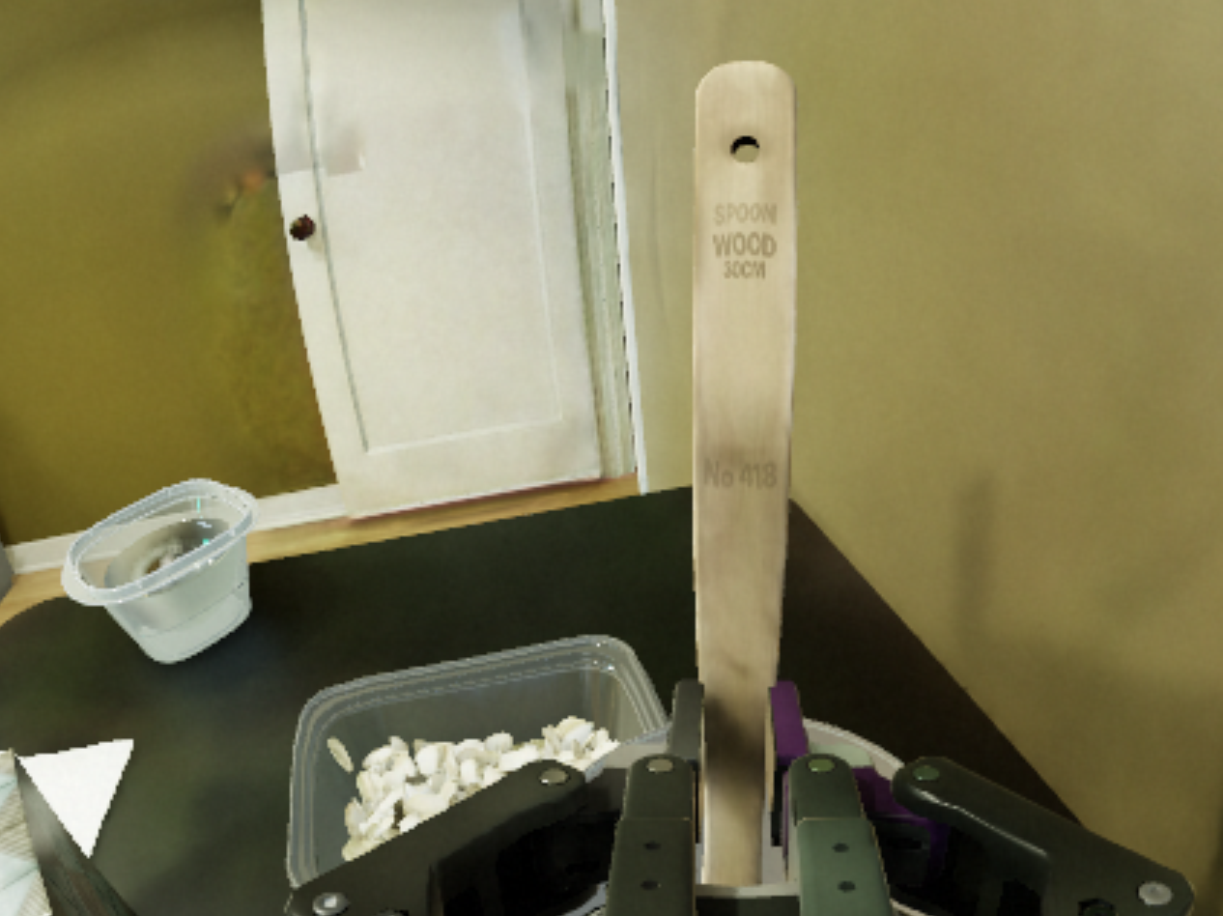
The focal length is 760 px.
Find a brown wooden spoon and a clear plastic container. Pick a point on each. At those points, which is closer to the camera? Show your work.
Brown wooden spoon: pixel (737, 381), depth ≈ 15.8 cm
Clear plastic container: pixel (172, 624), depth ≈ 44.8 cm
Compare the depths: 15.8 < 44.8
Closer to the camera: brown wooden spoon
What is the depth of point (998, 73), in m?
0.32
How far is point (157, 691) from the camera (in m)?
0.44
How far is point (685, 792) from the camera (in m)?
0.12
